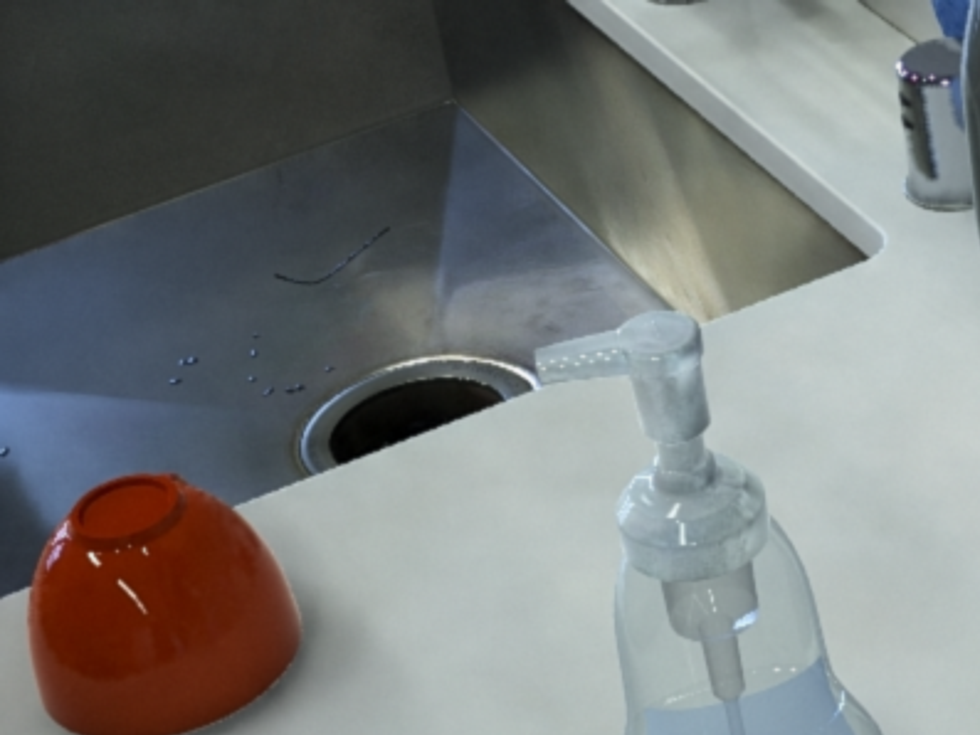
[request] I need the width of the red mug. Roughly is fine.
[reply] 3 in
